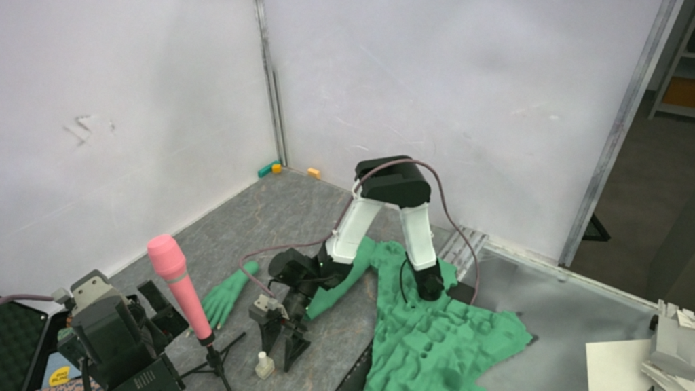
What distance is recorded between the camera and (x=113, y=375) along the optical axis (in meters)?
0.46

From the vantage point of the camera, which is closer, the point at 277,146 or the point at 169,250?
the point at 169,250

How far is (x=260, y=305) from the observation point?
78.2cm

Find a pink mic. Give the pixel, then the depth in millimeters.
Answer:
(173, 266), 621 millimeters

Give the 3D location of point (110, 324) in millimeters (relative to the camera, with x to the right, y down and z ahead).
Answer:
(-267, 146, 451)

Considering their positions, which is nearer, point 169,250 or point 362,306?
point 169,250

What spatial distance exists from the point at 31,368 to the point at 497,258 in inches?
45.90

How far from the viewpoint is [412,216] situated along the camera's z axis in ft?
2.62

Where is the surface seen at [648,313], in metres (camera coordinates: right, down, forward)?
(0.719, 0.283, 0.955)

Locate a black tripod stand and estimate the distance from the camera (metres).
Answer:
(216, 361), 0.818 metres

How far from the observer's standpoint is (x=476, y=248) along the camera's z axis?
3.811 feet

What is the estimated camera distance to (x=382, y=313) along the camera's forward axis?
950 mm

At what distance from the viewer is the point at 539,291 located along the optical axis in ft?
3.34

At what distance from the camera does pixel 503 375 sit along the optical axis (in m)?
0.84

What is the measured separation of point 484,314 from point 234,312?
1.991 feet

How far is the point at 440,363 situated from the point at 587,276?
5.231 ft

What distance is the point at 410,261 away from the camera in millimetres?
917

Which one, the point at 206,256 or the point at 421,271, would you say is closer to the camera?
the point at 421,271

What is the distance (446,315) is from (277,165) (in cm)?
85.2
